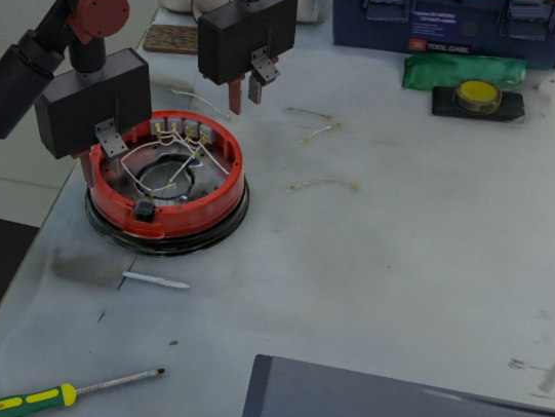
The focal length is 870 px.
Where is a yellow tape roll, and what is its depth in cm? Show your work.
Pixel: (477, 103)
Opposite edges: (454, 91), (500, 102)
Size in pixels = sqrt((500 - 454)^2 + (102 - 91)^2) = 47 px
Physical size: about 7.0 cm
Distance from the camera = focal length * physical size / size in pixels = 870 * 7.0 / 47 = 129.6 cm
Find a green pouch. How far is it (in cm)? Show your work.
Pixel: (507, 76)
Opposite edges: (404, 72), (525, 72)
Size in pixels = 525 - 404 = 121 px
Physical size: about 19.0 cm
Distance from the camera = focal length * physical size / size in pixels = 870 * 19.0 / 121 = 136.6 cm
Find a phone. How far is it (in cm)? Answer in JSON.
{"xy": [177, 37], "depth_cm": 153.9}
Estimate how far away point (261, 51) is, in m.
1.183
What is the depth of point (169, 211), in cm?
114.3
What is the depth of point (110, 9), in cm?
89.8
